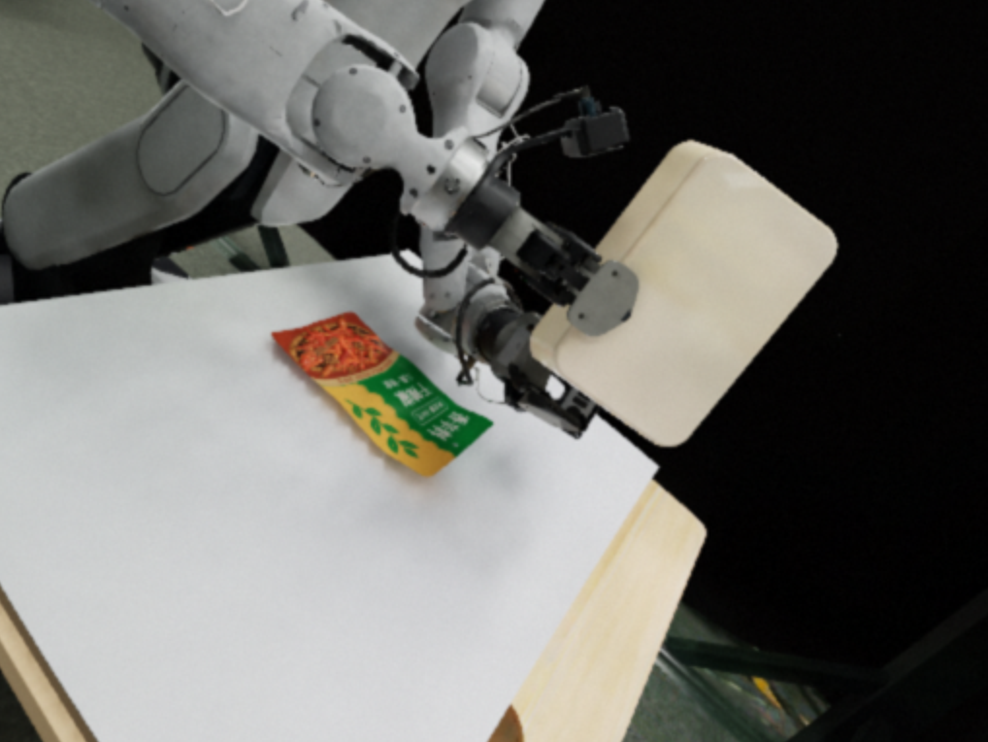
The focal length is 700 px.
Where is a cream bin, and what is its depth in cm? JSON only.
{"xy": [705, 321], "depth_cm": 53.8}
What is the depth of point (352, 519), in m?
0.60
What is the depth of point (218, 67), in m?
0.48
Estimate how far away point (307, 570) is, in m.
0.53
